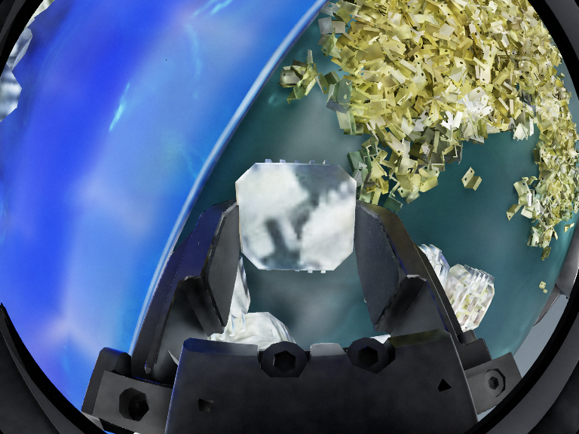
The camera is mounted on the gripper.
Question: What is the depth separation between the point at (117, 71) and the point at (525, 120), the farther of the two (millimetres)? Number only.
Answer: 35

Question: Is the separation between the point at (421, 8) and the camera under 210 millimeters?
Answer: Yes.

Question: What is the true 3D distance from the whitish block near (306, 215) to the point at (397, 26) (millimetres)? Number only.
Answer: 117

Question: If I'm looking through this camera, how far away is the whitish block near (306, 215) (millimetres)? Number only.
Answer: 94

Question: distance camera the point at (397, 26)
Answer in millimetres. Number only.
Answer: 99

